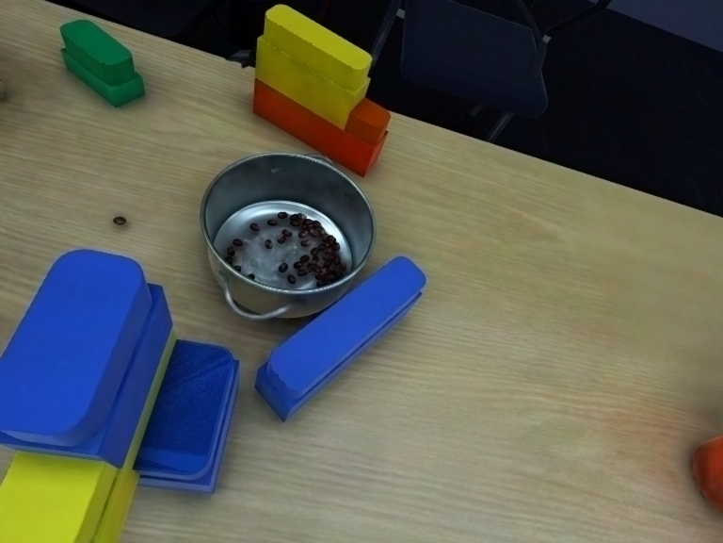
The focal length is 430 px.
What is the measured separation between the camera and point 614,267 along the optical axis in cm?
44.4

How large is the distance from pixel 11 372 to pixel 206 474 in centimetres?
11.0

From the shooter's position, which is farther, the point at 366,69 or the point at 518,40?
the point at 518,40

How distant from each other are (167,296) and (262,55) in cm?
21.7

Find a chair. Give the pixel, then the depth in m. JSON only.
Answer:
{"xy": [441, 57], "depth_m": 1.112}

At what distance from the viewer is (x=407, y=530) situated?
0.888 ft

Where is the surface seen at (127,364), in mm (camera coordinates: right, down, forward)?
(-82, 33, 152)

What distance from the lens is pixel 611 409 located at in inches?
13.99

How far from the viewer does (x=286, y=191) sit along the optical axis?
1.188 ft

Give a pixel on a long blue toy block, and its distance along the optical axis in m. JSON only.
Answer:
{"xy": [347, 337], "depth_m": 0.263}

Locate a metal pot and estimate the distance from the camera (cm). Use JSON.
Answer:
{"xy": [267, 180], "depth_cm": 34.5}

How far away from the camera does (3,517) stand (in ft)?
0.452

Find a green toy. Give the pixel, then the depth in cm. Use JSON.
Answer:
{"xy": [115, 74], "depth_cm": 36.0}

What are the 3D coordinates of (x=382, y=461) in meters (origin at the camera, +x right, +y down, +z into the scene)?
(0.014, 0.126, 0.288)

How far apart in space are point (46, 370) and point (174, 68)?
38.4 centimetres

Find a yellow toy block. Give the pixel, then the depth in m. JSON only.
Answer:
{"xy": [294, 53], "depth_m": 0.353}

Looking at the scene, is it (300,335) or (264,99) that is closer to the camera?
(300,335)

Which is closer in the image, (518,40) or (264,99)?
(264,99)

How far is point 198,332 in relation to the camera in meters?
0.299

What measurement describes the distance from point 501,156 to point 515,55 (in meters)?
0.914

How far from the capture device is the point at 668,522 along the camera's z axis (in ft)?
1.044

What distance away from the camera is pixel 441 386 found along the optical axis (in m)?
0.326
